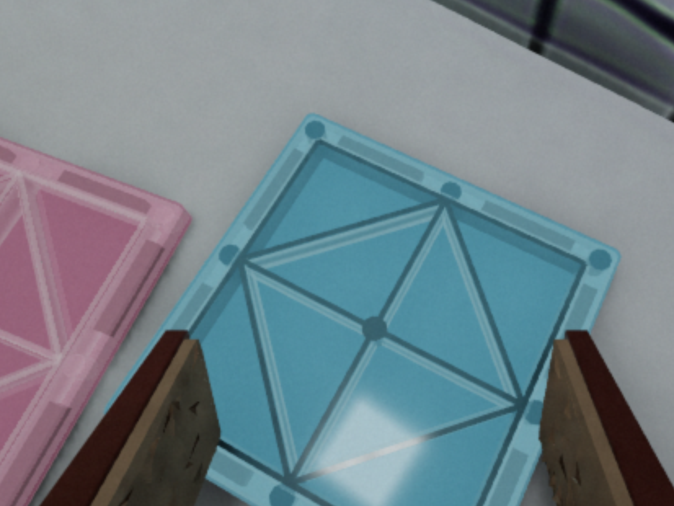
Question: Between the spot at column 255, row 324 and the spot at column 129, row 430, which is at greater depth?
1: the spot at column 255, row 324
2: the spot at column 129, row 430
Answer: 1

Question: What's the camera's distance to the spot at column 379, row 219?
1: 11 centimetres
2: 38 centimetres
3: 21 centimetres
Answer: 1

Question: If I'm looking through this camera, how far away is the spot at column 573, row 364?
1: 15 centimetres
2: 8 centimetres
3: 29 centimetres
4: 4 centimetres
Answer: 2

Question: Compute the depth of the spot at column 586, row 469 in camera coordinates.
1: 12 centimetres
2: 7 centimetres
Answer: 2

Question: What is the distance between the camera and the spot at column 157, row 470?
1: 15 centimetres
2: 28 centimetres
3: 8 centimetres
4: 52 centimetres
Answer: 3

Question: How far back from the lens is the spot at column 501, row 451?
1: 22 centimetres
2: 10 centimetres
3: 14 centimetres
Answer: 2

